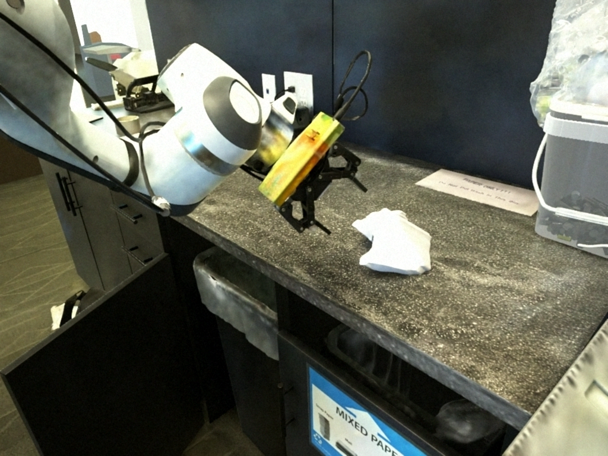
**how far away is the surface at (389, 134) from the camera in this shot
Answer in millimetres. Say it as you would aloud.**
One thousand two hundred sixty-two millimetres.

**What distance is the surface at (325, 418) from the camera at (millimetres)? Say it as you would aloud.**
Eight hundred forty-three millimetres.

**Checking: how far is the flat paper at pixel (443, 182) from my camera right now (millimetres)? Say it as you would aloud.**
One thousand sixty-three millimetres.

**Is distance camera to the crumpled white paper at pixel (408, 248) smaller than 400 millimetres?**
No.

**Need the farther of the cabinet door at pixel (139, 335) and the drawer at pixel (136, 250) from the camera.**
The drawer.

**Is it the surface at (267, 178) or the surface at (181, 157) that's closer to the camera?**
The surface at (181, 157).

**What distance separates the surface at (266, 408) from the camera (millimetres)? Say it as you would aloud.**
One thousand two hundred ten millimetres.

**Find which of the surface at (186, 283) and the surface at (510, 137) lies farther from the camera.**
The surface at (186, 283).

